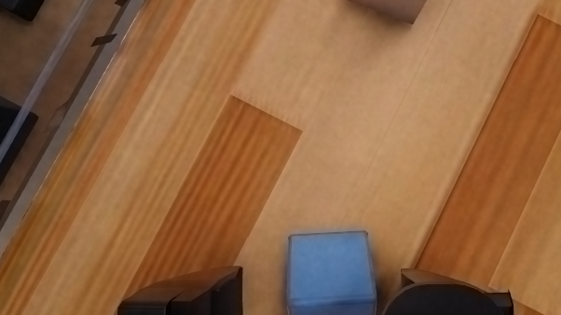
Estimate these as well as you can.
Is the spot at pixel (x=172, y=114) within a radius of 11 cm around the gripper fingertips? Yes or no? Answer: Yes.
